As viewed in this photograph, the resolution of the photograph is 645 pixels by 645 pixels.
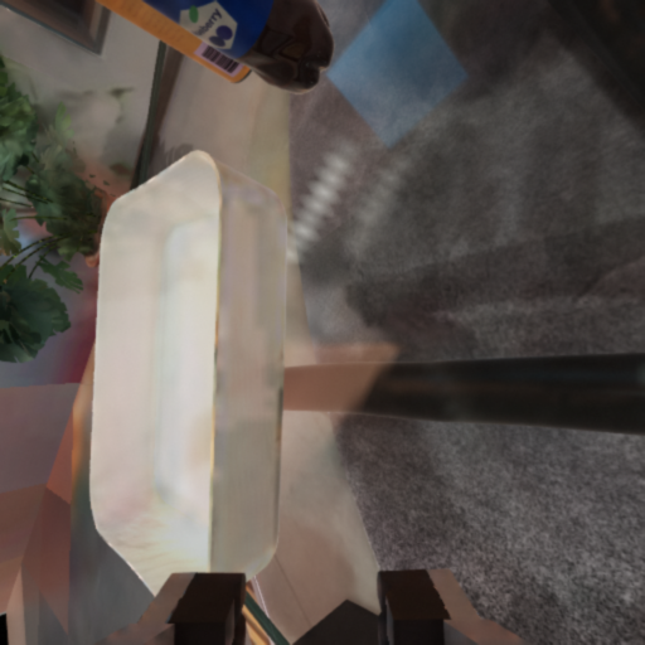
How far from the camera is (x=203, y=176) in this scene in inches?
12.47

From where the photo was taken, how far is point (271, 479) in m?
0.295

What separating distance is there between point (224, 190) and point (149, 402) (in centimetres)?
31.4

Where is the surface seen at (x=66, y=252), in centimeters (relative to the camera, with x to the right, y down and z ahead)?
(-84.8, -23.1, 122.3)

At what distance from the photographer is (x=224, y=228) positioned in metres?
0.256

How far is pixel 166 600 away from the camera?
0.065 m

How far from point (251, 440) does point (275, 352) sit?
69mm

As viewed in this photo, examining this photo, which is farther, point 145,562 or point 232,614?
point 145,562

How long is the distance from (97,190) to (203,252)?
1090 mm

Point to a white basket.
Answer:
(184, 464)

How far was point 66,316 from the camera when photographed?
1.075 metres

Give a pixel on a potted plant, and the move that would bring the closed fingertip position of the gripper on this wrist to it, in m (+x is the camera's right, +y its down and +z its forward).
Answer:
(35,304), offset (-0.752, -0.107, 0.895)

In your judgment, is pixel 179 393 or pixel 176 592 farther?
pixel 179 393

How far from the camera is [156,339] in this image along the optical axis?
0.464 metres

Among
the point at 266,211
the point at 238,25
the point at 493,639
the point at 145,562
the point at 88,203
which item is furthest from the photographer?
the point at 88,203

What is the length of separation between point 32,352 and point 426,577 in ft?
3.729

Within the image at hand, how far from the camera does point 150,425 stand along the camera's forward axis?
0.460m

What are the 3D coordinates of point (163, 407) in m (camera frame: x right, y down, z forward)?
(-0.198, 0.106, 0.459)

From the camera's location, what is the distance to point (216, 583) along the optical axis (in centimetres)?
7.0
